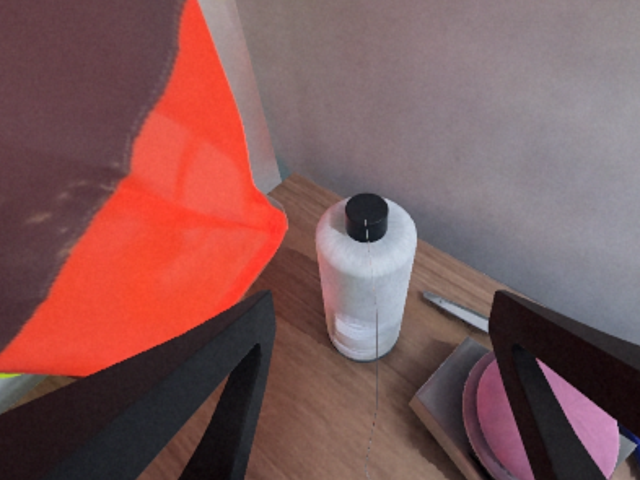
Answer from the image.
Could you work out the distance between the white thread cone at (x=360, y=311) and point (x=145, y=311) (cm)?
9.8 cm
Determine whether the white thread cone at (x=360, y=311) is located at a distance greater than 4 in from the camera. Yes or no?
yes
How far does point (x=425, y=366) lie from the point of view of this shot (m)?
0.213 m
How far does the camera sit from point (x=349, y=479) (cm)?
18.6 cm
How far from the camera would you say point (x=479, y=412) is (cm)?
14.8 cm
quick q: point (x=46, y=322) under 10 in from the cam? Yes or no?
yes
